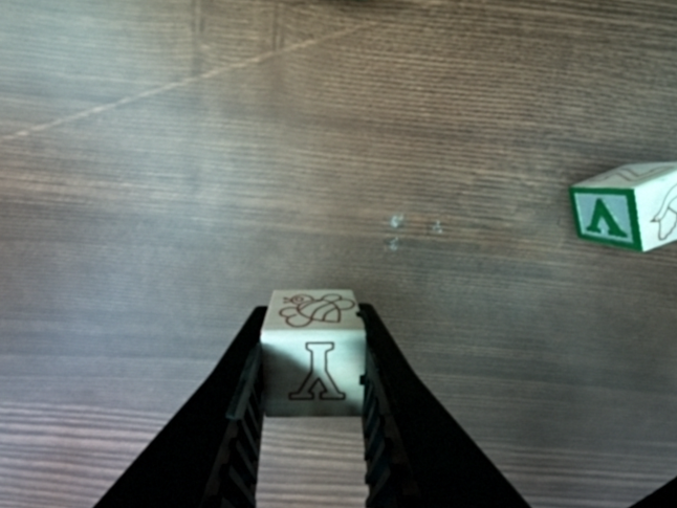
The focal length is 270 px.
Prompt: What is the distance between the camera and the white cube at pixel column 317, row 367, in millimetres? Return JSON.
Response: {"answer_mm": 78}

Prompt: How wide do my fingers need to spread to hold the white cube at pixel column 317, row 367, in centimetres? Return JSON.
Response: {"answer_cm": 2.9}

